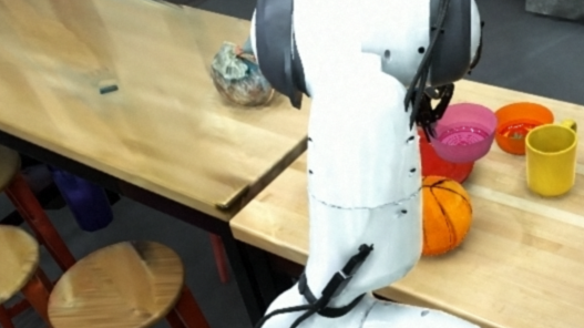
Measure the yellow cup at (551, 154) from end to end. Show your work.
Real span ~ 12.7 cm
Edge pixels: (551, 124), (551, 196)
Apparent span = 196 - 124 = 72 px
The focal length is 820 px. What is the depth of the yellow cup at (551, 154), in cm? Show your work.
Distance from the camera = focal length * real span / apparent span = 820 * 12.7 / 72 = 144.6 cm
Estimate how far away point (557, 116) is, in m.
1.622
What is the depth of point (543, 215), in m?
1.427
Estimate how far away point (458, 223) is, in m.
1.346
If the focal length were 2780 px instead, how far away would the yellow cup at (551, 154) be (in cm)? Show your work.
Distance from the camera = focal length * real span / apparent span = 2780 * 12.7 / 72 = 490.4 cm
